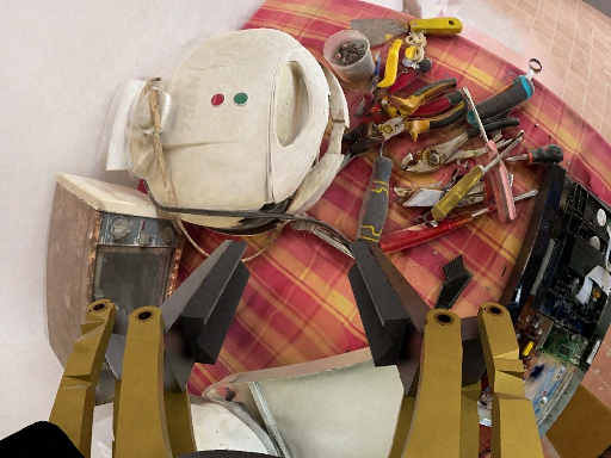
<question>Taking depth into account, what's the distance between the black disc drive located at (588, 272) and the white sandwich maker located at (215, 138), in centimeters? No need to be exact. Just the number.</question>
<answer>52</answer>
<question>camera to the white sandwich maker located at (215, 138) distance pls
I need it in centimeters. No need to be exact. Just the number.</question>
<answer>29</answer>
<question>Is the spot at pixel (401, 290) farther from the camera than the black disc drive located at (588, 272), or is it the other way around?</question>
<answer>black disc drive located at (588, 272)</answer>
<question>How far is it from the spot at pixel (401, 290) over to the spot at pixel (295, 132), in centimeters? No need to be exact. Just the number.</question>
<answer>28</answer>
